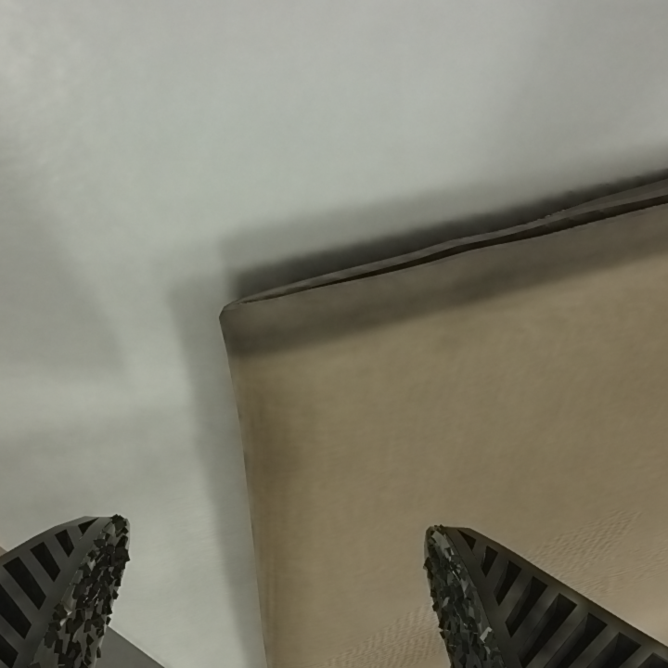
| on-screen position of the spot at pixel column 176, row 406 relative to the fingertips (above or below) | above |
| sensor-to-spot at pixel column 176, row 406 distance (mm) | 144 |
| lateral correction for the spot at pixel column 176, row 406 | left |
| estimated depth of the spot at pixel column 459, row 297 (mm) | 123 |
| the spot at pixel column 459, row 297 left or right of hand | right |
